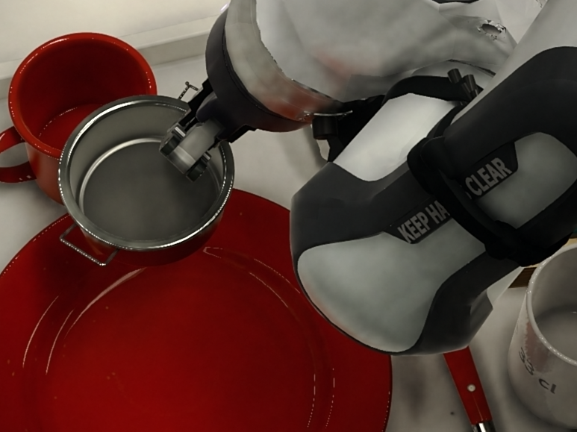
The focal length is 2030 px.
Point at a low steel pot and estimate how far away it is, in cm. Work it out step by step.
Position in the image: (93, 167)
Opposite edges: (120, 99), (164, 264)
Size in the image = √((164 - 120)² + (264 - 99)²) = 171 px
Real size ≈ 9.9 cm
Depth = focal length × real size / size in the image = 2030 × 9.9 / 171 = 117.5 cm
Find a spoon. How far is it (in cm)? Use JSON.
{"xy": [475, 392], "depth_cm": 122.9}
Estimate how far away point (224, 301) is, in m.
1.267
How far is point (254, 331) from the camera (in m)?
1.257
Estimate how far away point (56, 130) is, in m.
1.327
